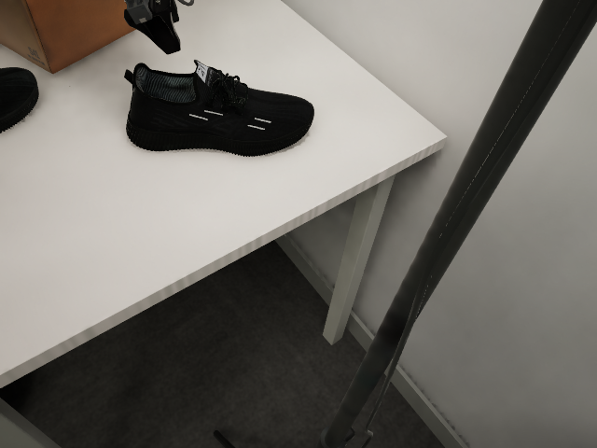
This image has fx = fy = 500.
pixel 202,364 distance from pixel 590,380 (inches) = 34.7
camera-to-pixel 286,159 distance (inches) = 28.0
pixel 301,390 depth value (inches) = 49.9
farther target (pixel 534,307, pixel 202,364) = pixel 202,364
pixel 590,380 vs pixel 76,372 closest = pixel 590,380
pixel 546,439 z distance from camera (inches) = 35.7
